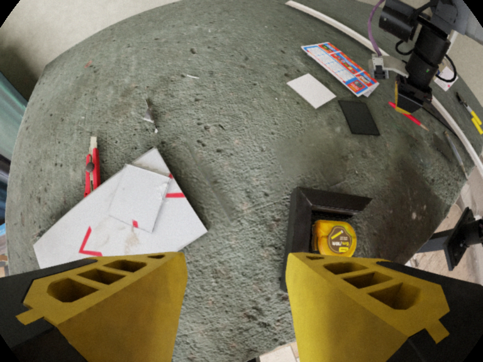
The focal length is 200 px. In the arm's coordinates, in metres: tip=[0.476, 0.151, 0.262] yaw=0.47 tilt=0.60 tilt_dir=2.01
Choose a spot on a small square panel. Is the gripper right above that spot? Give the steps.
Small square panel: at (134, 192)
Where the gripper would land: (237, 255)
Error right in the image ≈ -0.168 m
Error up in the image ≈ 0.089 m
Image right, in the arm's axes = (cos(yaw), sin(yaw)) = (cos(0.47), sin(0.47)) = (0.892, 0.453)
Image up, in the arm's axes = (-sin(yaw), cos(yaw)) = (-0.453, 0.892)
Move = error right × image right + error up × image up = -0.168 × (0.892, 0.453) + 0.089 × (-0.453, 0.892) = (-0.190, 0.003) m
Target = tip + move = (0.476, 0.151) + (-0.190, 0.003) = (0.286, 0.154) m
Length of the move = √((-0.190)² + 0.003²) = 0.190 m
Lined up (within 0.02 m)? 0.190 ≥ 0.02, so no
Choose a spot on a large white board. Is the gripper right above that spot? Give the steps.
Large white board: at (70, 240)
Where the gripper would land: (237, 255)
Error right in the image ≈ -0.308 m
Error up in the image ≈ -0.006 m (measured in the arm's xy plane; from this camera angle, the point appears above the landing spot)
Image right, in the arm's axes = (cos(yaw), sin(yaw)) = (cos(0.47), sin(0.47)) = (0.892, 0.453)
Image up, in the arm's axes = (-sin(yaw), cos(yaw)) = (-0.453, 0.892)
Move = error right × image right + error up × image up = -0.308 × (0.892, 0.453) + (-0.006) × (-0.453, 0.892) = (-0.272, -0.145) m
Target = tip + move = (0.476, 0.151) + (-0.272, -0.145) = (0.204, 0.006) m
Length of the move = √((-0.272)² + (-0.145)²) = 0.308 m
Lined up (within 0.02 m)? 0.308 ≥ 0.02, so no
